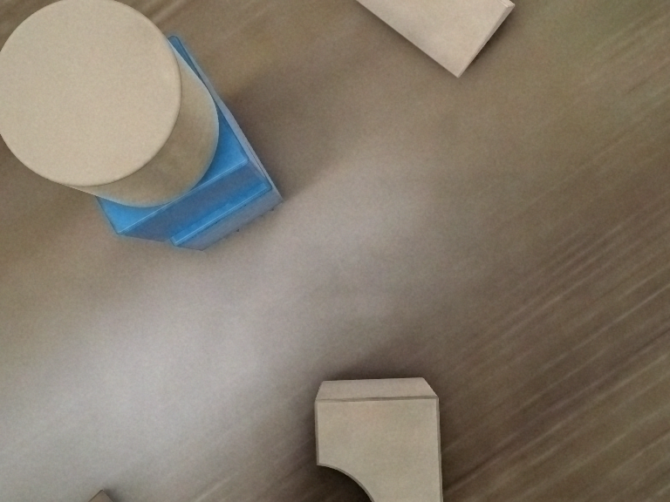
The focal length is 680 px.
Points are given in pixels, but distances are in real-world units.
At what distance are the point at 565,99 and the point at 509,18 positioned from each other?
0.028 metres

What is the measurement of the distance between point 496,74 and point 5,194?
14.4 centimetres

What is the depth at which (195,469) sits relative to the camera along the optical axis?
0.620ft

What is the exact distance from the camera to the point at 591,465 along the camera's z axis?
186mm

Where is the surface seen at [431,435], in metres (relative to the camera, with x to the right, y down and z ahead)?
(0.023, 0.044, 0.160)

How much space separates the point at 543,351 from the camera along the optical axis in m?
0.188

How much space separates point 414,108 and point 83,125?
0.109 meters

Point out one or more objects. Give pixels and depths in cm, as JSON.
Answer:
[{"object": "short plain wooden cylinder", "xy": [106, 59], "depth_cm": 10.4}, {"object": "plain wooden arch", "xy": [365, 419], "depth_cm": 16.0}]

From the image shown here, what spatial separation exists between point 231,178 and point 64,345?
0.087 m

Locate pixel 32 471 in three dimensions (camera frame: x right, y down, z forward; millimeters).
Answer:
(-85, 62, 190)

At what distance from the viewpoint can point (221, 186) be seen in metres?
0.140

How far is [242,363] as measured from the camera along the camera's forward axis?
19.0cm

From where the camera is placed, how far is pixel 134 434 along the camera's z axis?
0.623ft

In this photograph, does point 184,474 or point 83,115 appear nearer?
point 83,115

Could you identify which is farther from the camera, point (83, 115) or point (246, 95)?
point (246, 95)

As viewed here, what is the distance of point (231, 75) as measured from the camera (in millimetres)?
193

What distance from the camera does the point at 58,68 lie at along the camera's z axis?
0.104 m

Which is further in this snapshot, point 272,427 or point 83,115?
point 272,427
